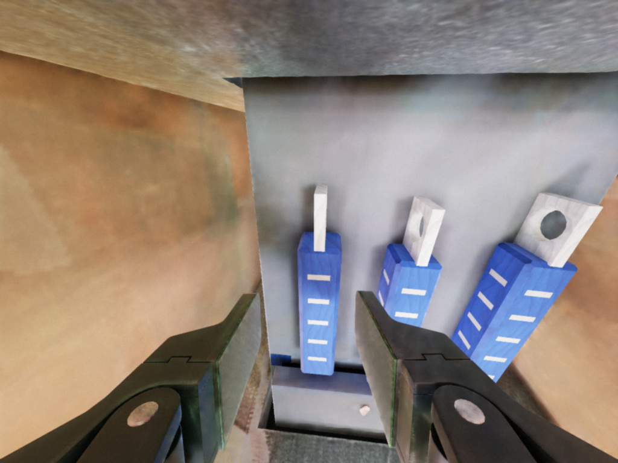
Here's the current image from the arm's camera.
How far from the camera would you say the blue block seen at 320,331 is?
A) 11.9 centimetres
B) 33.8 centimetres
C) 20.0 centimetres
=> A)
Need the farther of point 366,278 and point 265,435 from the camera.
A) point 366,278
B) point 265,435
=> B)
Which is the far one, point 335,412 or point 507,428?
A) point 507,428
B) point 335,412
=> B)
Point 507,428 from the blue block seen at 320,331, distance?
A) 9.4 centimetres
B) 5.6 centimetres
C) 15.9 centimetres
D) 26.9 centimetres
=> A)
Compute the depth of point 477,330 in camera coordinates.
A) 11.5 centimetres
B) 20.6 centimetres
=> A)
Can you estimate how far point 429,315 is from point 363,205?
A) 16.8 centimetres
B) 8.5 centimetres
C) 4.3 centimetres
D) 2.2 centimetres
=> B)
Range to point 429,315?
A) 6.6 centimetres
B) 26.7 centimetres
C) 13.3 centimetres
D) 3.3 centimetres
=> C)
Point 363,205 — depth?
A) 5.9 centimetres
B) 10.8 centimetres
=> B)
